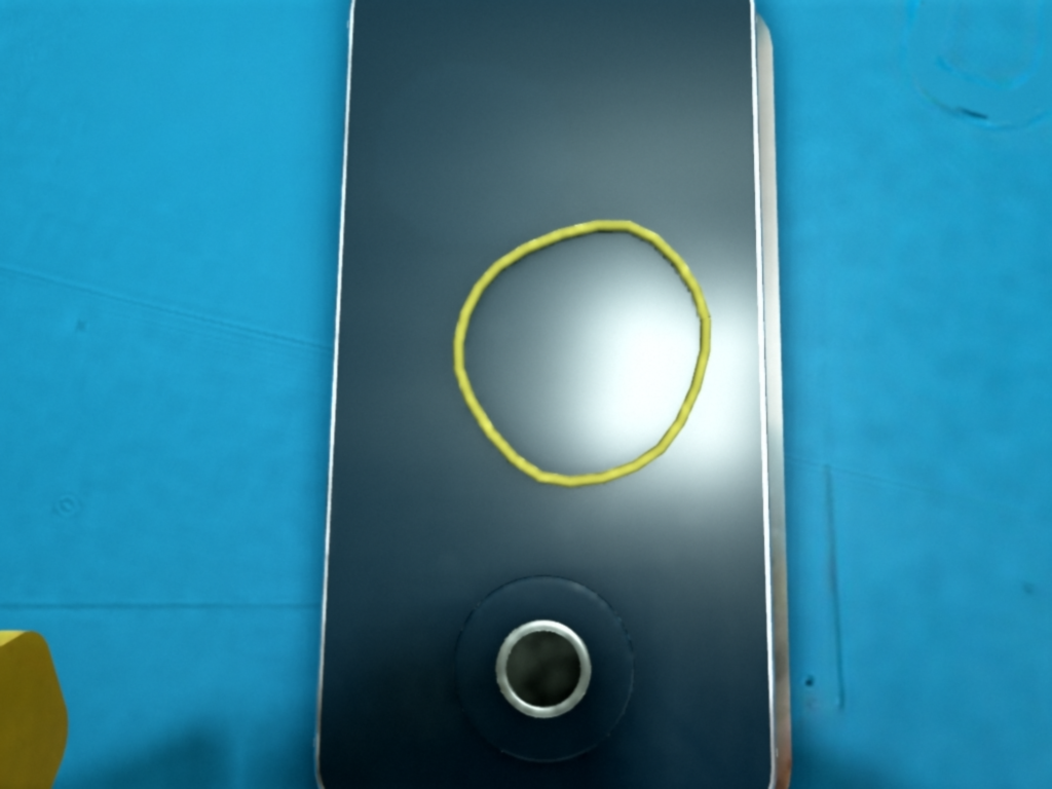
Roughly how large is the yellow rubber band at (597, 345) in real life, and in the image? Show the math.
Real size ≈ 4.5 cm
Opposite edges: (477, 421), (698, 283)
Size in the image = sqrt((698 - 477)^2 + (421 - 283)^2) = 261 px
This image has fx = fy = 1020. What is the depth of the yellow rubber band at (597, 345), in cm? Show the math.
Distance from the camera = focal length * real size / size in the image = 1020 * 4.5 / 261 = 17.6 cm
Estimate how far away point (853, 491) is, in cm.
18.7
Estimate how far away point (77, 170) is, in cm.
20.5
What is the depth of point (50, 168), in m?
0.205
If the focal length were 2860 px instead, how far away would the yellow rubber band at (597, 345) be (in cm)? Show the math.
Distance from the camera = focal length * real size / size in the image = 2860 * 4.5 / 261 = 49.3 cm
